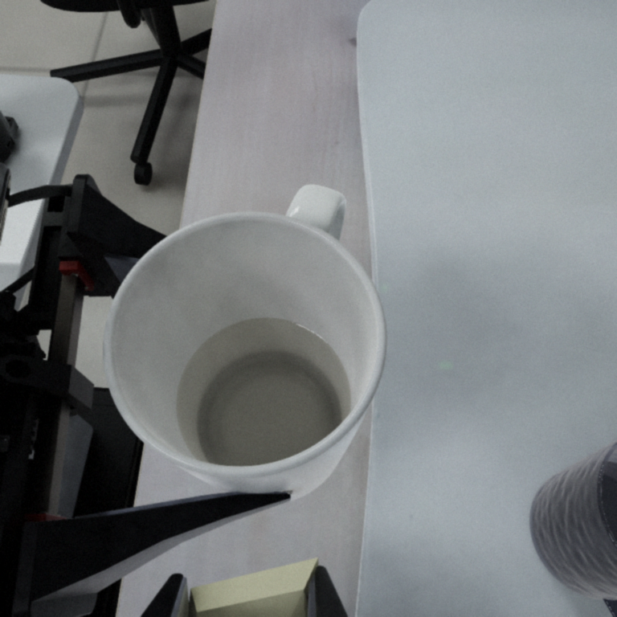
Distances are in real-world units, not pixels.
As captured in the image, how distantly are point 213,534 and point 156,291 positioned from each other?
0.265 meters

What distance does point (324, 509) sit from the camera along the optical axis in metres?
0.415

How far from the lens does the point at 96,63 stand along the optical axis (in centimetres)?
150.2

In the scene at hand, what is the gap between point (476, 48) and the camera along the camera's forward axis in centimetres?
53.5

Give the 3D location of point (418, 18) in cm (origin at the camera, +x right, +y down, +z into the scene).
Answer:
(10.2, -26.8, 55.2)

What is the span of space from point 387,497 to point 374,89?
1.106 feet

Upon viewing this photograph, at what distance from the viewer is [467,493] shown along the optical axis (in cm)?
36.6

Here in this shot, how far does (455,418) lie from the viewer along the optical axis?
1.266 feet

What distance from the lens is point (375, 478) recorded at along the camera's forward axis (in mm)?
369

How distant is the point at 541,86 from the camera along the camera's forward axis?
51.5 cm

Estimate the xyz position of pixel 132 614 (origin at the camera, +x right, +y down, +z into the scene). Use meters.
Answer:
(-0.113, 0.197, 0.387)

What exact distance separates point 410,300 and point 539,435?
12.2cm

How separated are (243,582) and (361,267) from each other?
0.104m

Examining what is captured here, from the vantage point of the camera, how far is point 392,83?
51.6cm

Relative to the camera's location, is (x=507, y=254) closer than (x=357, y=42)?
Yes

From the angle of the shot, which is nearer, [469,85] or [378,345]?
[378,345]

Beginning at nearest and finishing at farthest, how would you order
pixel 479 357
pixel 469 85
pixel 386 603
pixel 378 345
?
pixel 378 345 → pixel 386 603 → pixel 479 357 → pixel 469 85

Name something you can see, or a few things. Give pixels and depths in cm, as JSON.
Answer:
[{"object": "white cup", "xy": [204, 357], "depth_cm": 24.9}]
